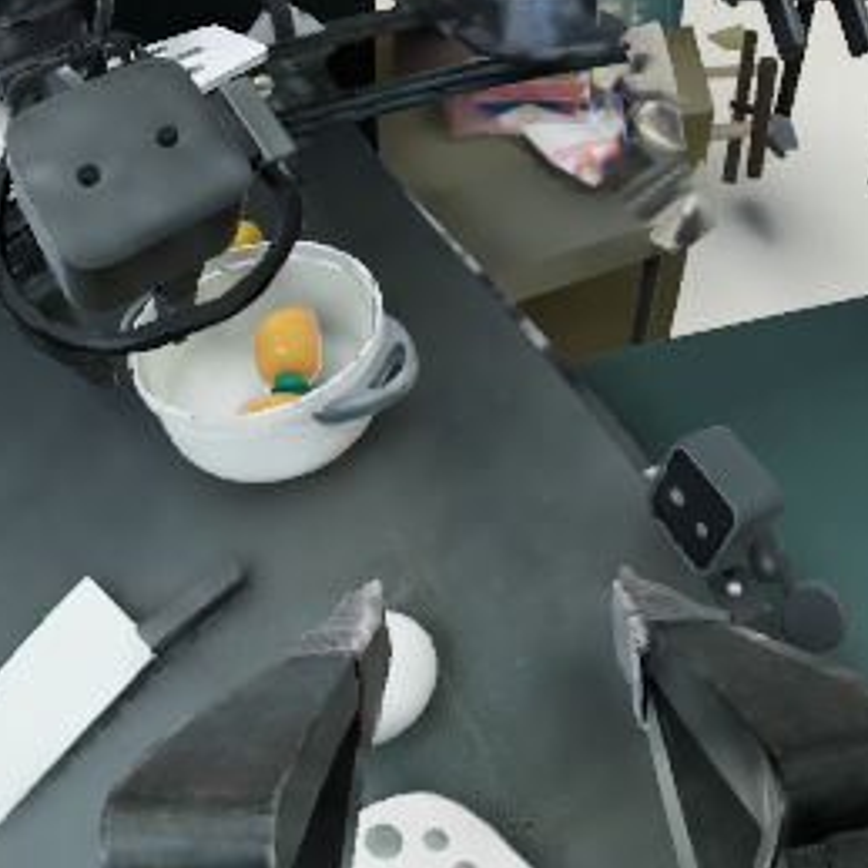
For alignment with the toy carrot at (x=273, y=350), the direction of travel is left.
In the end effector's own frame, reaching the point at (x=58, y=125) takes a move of 0.095m to the left, 0.094m up and 0.044m forward.
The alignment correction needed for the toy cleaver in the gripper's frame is 0.162m to the left and 0.101m down.
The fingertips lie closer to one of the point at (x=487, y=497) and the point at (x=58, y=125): the point at (x=58, y=125).
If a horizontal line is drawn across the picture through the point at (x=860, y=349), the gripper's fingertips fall below it.
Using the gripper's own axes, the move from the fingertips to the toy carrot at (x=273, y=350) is 0.089m to the left, 0.016m down and 0.220m forward.
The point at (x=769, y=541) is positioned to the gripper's right.
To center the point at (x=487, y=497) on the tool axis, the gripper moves 0.009m to the right and 0.072m down.
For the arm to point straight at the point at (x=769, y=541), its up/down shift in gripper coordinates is 0.065m down.
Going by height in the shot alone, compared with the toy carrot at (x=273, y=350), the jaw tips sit lower.
